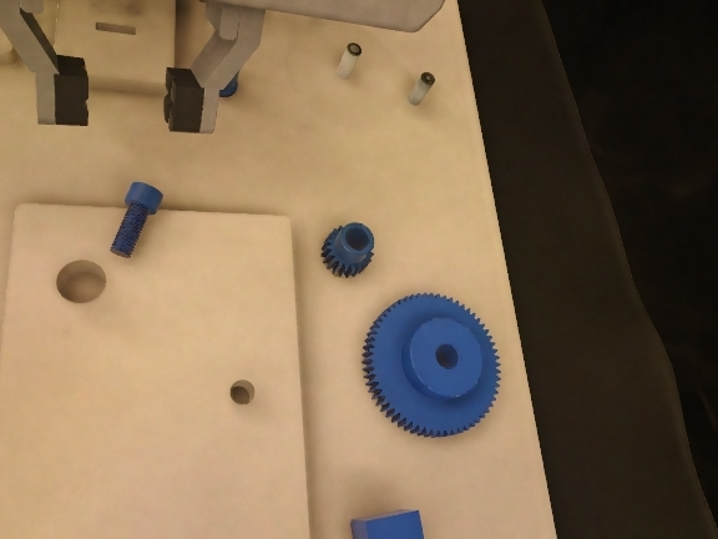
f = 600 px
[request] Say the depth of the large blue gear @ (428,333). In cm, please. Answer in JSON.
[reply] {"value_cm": 25.0}
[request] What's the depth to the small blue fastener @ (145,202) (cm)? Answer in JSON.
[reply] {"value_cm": 22.6}
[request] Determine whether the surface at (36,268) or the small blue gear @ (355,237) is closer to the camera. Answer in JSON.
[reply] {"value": "surface at (36,268)"}
